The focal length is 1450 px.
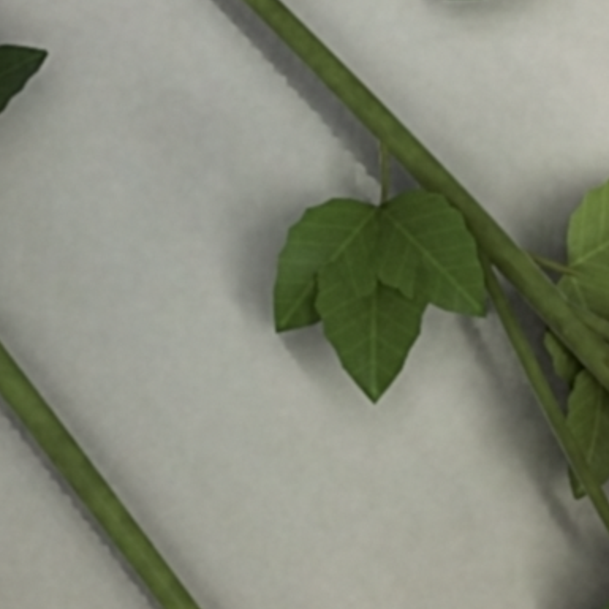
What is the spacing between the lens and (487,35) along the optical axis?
0.343m

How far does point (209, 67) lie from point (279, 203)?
3.7cm

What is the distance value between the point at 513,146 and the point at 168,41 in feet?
0.276

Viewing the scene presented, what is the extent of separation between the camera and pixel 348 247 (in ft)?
0.985

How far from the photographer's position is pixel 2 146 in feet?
1.074

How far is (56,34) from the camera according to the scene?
33.5 centimetres

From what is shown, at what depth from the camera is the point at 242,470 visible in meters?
0.312

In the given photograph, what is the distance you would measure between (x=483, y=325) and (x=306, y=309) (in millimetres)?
47

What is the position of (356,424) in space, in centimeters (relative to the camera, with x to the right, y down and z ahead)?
(1.1, 2.6, 31.7)

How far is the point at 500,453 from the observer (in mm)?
317

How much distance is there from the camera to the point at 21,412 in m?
0.290

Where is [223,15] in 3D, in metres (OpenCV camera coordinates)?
(-0.019, -0.069, 0.340)

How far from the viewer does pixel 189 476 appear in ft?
1.021

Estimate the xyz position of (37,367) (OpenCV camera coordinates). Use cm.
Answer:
(-5.8, 1.4, 31.5)

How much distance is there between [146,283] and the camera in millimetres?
322
